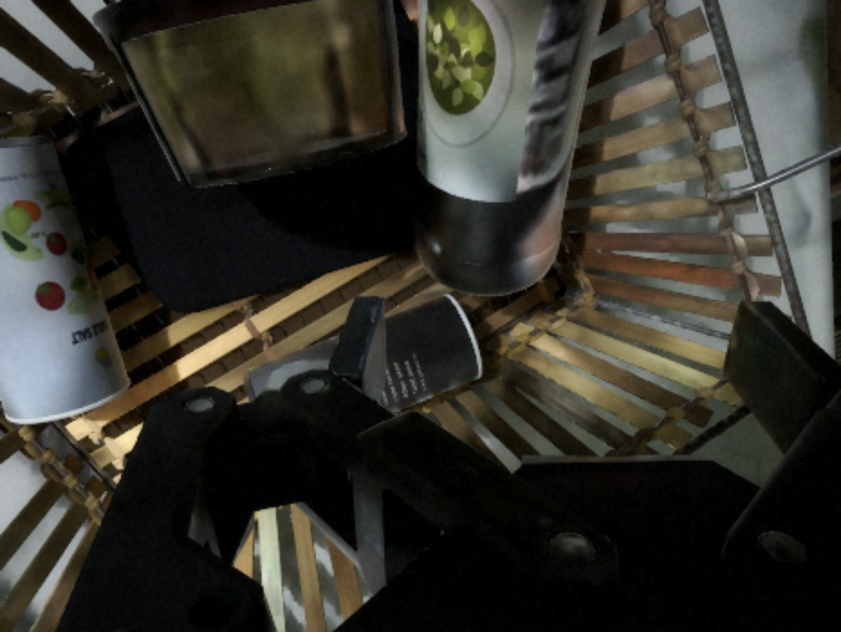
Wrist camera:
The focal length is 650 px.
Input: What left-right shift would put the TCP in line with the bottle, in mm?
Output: Left: 16 mm.
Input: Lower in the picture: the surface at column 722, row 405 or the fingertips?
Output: The surface at column 722, row 405.
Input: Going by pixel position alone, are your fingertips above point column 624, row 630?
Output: Yes.
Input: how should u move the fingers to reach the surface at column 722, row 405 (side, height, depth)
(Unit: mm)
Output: Right: 135 mm / down: 146 mm / forward: 162 mm.
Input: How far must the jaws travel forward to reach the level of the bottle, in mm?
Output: 60 mm.
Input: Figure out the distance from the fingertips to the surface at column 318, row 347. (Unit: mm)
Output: 124 mm.
